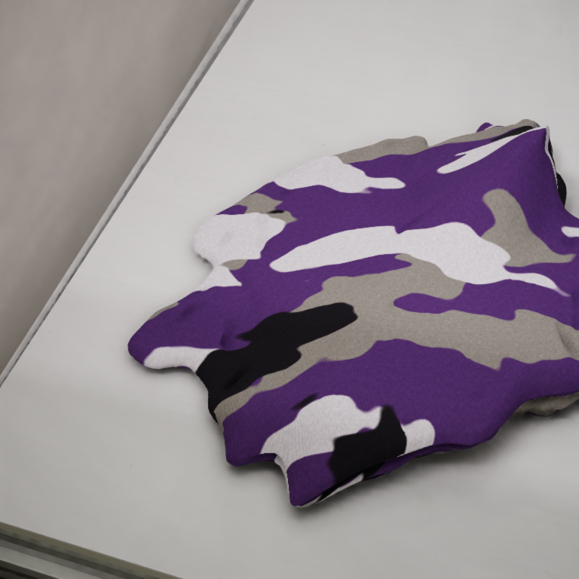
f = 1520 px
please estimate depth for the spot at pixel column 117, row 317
~44.5 inches
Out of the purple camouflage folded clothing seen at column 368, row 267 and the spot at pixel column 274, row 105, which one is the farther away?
The spot at pixel column 274, row 105
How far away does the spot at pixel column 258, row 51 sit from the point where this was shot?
~51.0 inches
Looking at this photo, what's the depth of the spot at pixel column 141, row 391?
~42.5 inches
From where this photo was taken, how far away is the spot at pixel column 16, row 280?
~45.5 inches
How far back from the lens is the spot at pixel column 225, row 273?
~44.0 inches
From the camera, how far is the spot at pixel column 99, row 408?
~42.5 inches
